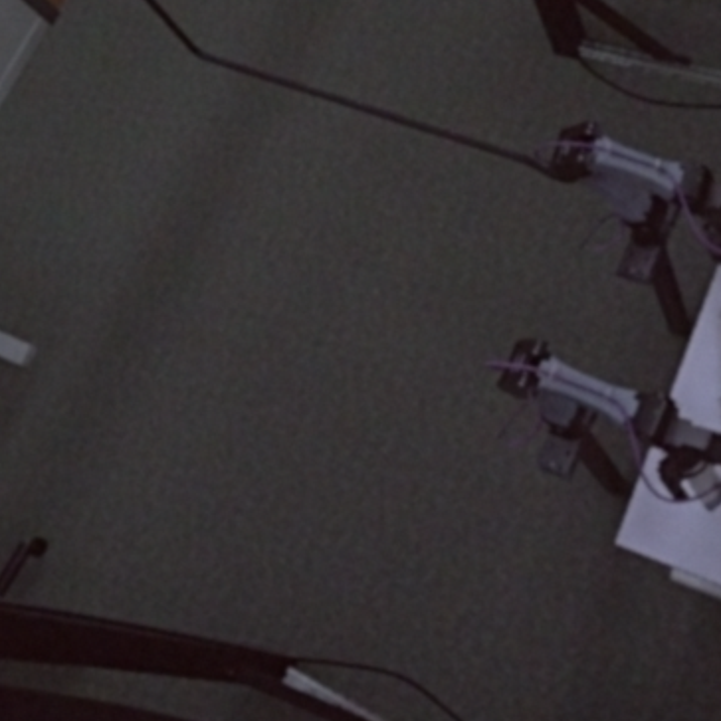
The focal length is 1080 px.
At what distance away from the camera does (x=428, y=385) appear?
308.3 centimetres

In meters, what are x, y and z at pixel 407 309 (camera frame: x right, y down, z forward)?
(0.137, -0.149, 3.185)

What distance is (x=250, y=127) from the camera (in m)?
3.63

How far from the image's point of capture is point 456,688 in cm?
279.2

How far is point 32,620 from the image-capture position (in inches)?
79.01

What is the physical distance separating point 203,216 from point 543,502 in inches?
58.63

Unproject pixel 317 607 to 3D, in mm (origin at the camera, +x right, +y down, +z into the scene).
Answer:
(-109, 656, 3000)

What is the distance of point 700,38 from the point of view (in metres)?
3.11

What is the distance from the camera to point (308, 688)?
9.525 ft

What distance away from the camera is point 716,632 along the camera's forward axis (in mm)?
2594

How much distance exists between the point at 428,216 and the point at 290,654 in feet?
4.26

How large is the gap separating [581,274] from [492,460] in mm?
581

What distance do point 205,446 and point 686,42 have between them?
187.6cm

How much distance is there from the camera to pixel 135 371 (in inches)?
136.78

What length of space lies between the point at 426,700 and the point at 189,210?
1.73 m

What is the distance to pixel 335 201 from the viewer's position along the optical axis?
11.166 feet

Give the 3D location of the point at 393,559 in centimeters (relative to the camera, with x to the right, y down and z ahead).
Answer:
(9.1, 52.9, 296.1)
